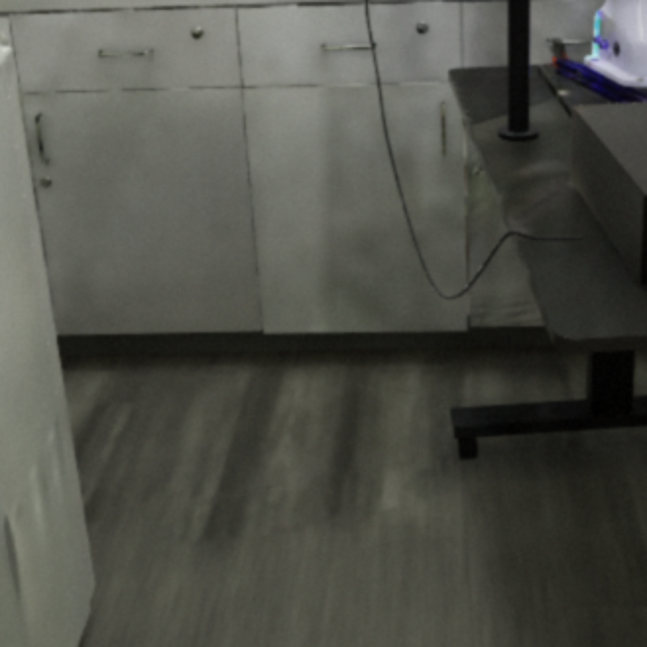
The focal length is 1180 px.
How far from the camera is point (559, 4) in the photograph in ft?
7.288

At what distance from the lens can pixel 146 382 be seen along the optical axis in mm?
2645

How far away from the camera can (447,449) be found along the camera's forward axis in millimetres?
2326

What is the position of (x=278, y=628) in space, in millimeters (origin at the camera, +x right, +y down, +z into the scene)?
(-67, 468, 1923)

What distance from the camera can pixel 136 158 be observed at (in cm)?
244.8

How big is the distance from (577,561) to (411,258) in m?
0.754

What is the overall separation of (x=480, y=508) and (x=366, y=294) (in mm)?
578

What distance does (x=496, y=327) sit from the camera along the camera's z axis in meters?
2.655

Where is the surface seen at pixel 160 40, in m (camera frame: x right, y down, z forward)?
(-0.325, -0.565, 2.328)

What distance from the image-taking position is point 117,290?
2.593 m

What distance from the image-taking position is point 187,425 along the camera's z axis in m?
2.474

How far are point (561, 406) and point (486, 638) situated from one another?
546mm

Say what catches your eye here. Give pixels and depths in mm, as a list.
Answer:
- counter drawer (311, 46): 2305 mm

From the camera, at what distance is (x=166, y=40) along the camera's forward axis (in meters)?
2.327
